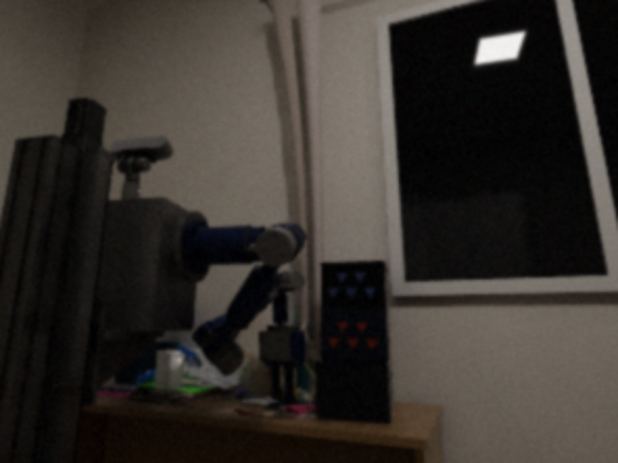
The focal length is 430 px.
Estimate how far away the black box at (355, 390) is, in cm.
97.5
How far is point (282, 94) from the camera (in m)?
1.666
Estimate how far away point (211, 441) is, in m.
1.382
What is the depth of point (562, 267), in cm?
114.5
